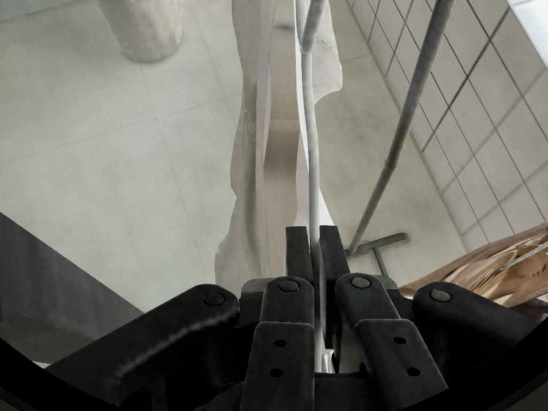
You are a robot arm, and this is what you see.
| the garment rack at (423, 69) observed depth (centimeters) | 78.0 |
| more distant of the surface at (357, 236) / the surface at (406, 314) | surface at (357, 236) |
| depth of the surface at (218, 302) (centimeters) | 12.6 |
| depth at the surface at (420, 330) (centimeters) | 12.7 |
| direct distance the surface at (406, 314)–the garment rack at (423, 69) (centimeters) | 70.8 |
| nearer to lens (the surface at (320, 13) / the surface at (382, 346)) | surface at (382, 346) |
